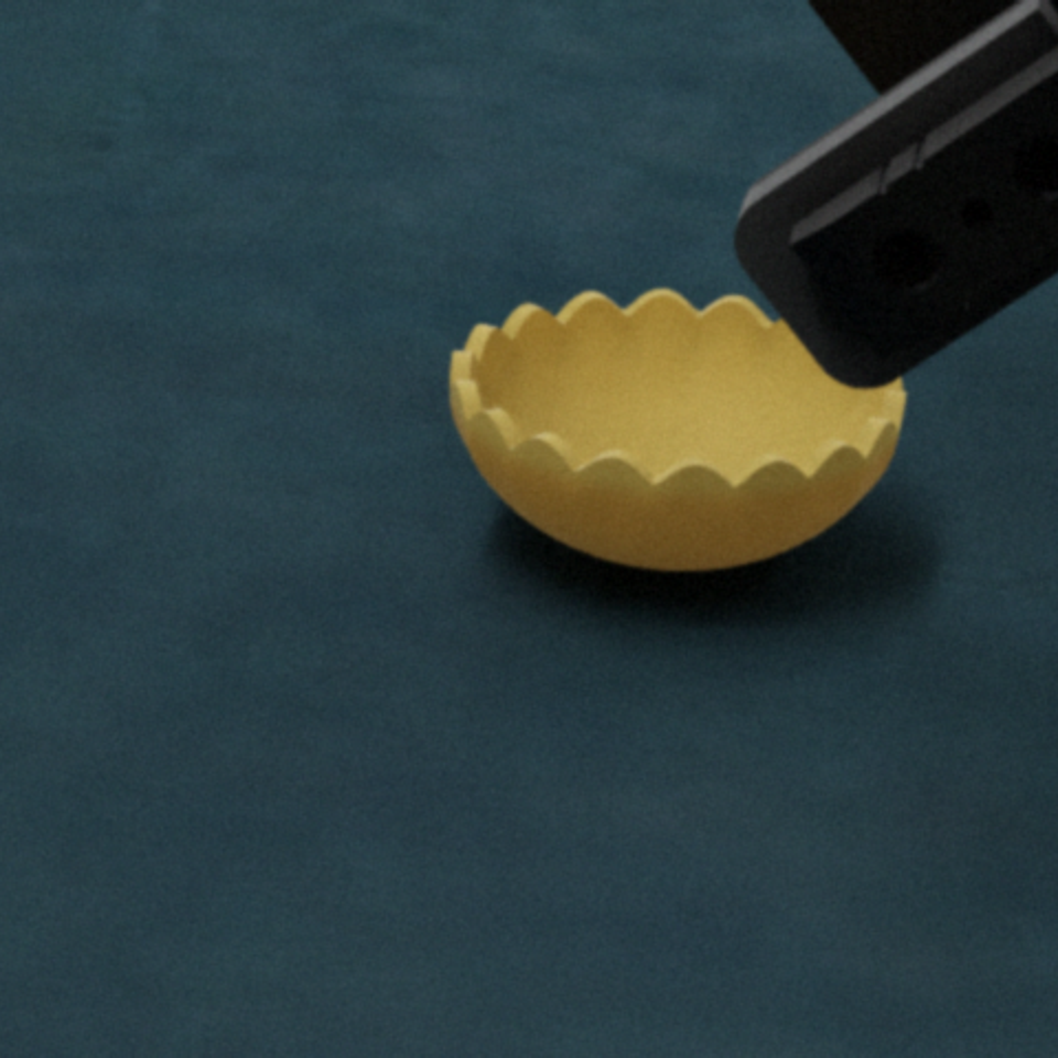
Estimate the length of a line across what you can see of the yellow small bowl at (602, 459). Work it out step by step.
Actual size ~ 4.5 cm
Opposite edges: (459, 429), (899, 429)
Size in pixels = 899 - 459 = 440 px
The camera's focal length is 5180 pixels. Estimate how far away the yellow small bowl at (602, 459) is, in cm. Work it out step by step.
Distance from the camera = focal length * actual size / size in pixels = 5180 * 4.5 / 440 = 53.0 cm
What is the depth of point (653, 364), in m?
0.562
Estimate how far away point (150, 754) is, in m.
0.498
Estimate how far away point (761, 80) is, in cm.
68.5
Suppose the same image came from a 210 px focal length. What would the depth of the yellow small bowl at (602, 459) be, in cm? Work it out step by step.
Distance from the camera = focal length * actual size / size in pixels = 210 * 4.5 / 440 = 2.1 cm
